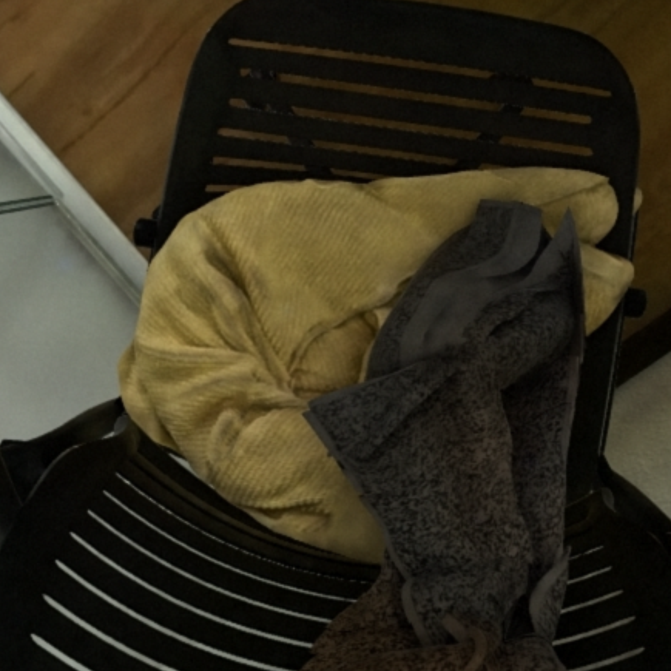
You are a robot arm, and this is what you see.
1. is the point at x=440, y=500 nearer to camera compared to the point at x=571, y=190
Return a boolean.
true
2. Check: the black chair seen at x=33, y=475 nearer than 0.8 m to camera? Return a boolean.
true
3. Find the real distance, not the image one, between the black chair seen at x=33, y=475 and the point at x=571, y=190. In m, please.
0.502
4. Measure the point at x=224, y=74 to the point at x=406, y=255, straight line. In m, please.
0.222
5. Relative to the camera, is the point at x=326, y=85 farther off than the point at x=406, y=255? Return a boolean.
true
